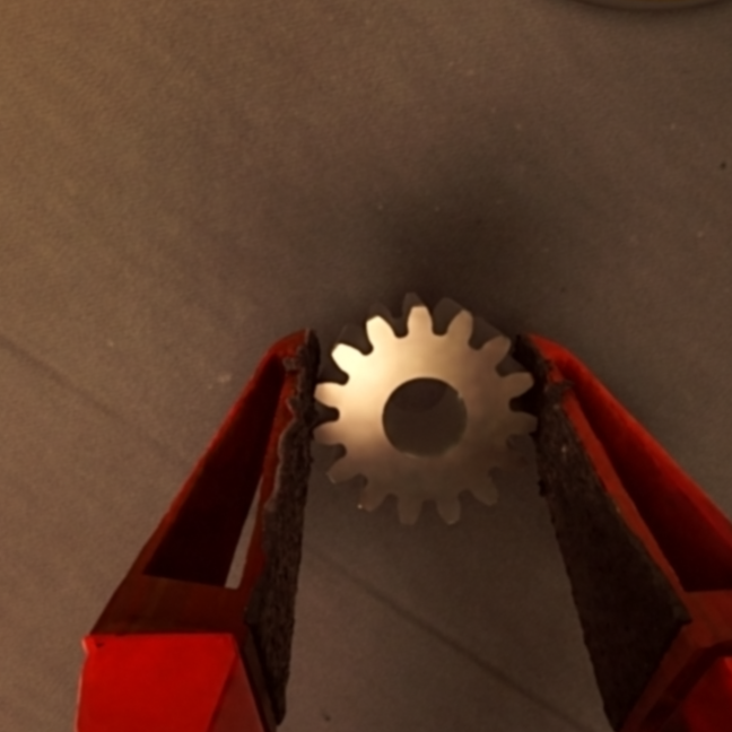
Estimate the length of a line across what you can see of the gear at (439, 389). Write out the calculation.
True size ≈ 4.4 cm
Opposite edges: (362, 508), (484, 321)
Apparent size = √((484 − 362)² + (508 − 321)²) = 223 px
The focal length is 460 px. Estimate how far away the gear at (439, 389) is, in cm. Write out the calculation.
Distance = focal length × true size ÷ apparent size = 460 × 4.4 ÷ 223 = 9.1 cm
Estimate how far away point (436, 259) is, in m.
0.133
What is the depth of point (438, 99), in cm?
12.8
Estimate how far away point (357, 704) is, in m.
0.149
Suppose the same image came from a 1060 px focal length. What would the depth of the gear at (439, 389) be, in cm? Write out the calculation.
Distance = focal length × true size ÷ apparent size = 1060 × 4.4 ÷ 223 = 20.9 cm
